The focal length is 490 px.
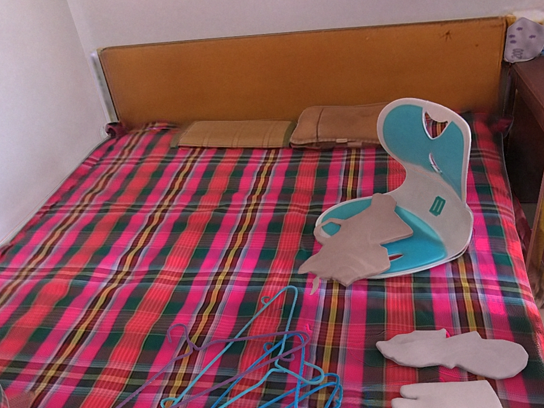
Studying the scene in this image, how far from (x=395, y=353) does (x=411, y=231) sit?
1.270 ft

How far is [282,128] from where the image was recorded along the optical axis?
1832mm

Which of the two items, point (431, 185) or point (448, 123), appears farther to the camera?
point (431, 185)

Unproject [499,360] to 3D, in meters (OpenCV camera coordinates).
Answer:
(0.416, 0.287, 0.875)

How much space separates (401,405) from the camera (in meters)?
0.827

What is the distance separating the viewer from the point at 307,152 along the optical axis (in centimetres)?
171.3

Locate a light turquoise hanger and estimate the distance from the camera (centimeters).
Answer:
(281, 369), 91.0 centimeters

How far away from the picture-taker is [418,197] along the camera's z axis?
1338 millimetres

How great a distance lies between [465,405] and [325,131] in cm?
107.8

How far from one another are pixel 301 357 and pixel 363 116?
1.021 m

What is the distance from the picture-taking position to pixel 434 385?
0.848 m

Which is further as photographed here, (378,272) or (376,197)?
(376,197)

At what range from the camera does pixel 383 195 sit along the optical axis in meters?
1.365

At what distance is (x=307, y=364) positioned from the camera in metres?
0.907

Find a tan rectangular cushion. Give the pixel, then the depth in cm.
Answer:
[278,135], 178.9 cm

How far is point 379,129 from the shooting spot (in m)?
1.298

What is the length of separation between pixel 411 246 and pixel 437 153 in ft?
0.759

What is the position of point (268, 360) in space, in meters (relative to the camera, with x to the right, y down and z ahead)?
(-0.006, 0.301, 0.929)

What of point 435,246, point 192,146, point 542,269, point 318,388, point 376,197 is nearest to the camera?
point 318,388
